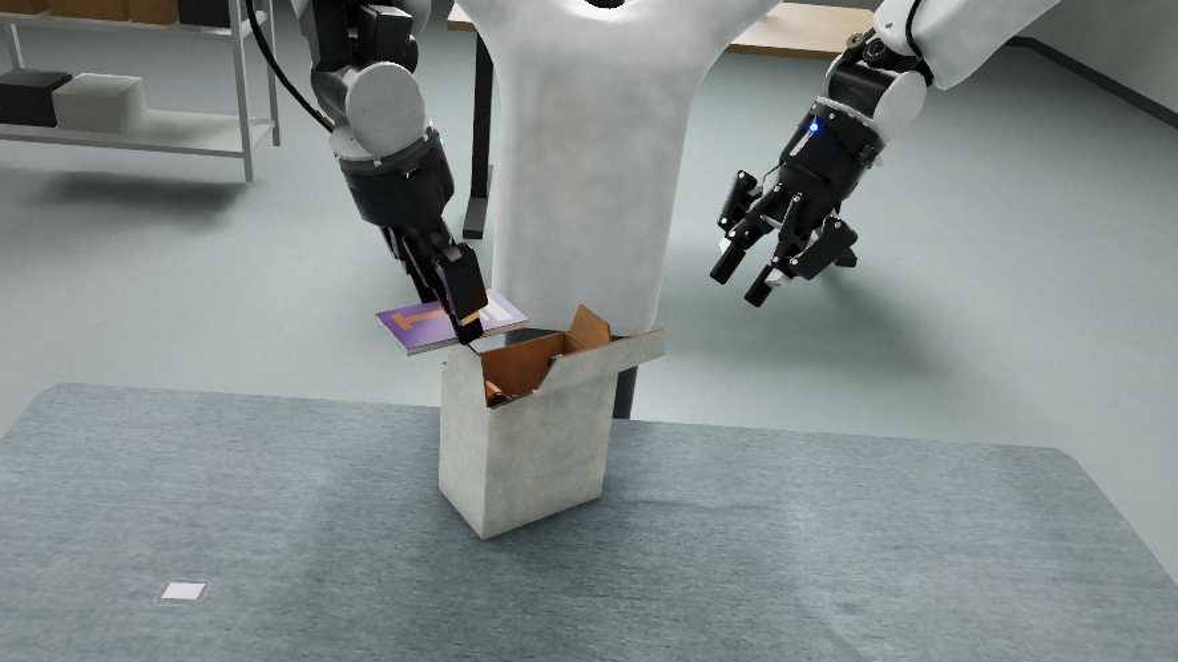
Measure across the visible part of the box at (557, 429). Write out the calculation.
Real size ≈ 16.7 cm
Opposite edges: (529, 340), (581, 503)
Size in pixels = √((581 - 529)² + (503 - 340)²) = 171 px
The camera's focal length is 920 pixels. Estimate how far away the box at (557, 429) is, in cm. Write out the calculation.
Distance = focal length × real size / size in pixels = 920 × 16.7 / 171 = 89.8 cm
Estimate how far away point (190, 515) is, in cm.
84.4
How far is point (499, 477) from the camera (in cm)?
81.5
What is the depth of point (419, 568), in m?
0.81
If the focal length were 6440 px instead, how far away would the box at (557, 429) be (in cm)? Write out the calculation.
Distance = focal length × real size / size in pixels = 6440 × 16.7 / 171 = 628.9 cm
